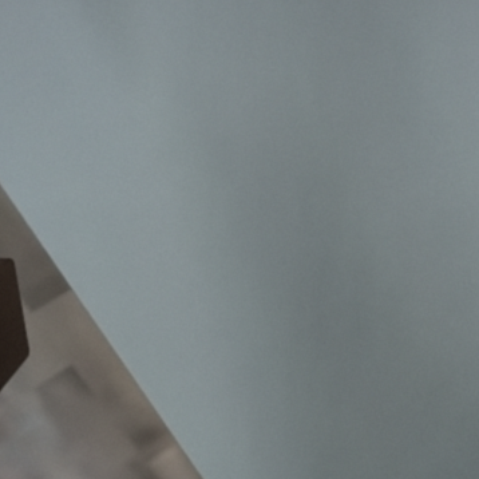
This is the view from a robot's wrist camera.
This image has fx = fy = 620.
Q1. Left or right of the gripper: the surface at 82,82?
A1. left

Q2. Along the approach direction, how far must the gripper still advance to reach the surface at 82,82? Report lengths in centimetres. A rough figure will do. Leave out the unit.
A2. 8

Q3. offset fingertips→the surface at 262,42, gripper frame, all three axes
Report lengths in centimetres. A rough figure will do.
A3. left: 1, up: 3 and forward: 9

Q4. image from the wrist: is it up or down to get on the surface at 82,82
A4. up

